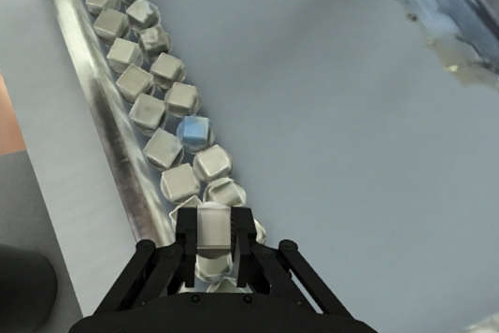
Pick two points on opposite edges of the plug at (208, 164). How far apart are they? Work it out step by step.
True size ≈ 2.6 cm
Edge pixels: (195, 169), (231, 157)
Apparent size = √((231 − 195)² + (169 − 157)²) = 38 px
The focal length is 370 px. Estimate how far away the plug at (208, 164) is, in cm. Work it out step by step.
Depth = focal length × true size ÷ apparent size = 370 × 2.6 ÷ 38 = 25.3 cm
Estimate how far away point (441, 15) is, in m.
0.307
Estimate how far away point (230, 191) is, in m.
0.236
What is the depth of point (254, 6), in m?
0.315
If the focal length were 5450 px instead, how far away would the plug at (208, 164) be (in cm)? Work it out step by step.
Depth = focal length × true size ÷ apparent size = 5450 × 2.6 ÷ 38 = 372.9 cm
